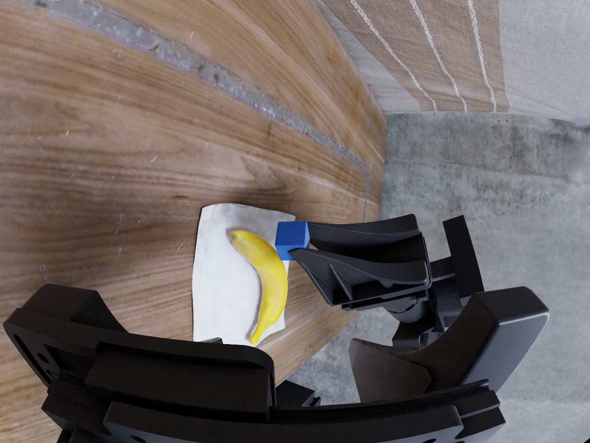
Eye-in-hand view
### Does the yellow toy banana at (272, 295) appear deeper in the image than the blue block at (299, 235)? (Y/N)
Y

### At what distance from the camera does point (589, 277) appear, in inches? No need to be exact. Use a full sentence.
From the viewpoint of this photo, point (589, 277) is 25 in away.

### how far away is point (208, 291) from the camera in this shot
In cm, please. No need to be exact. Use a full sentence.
Seen from the camera, point (208, 291) lies at a depth of 30 cm.

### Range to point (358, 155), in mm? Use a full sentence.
In this image, the depth of point (358, 155) is roughly 740 mm.

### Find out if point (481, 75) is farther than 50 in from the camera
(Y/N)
N

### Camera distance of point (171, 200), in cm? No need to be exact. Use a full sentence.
The range from the camera to point (171, 200) is 25 cm.

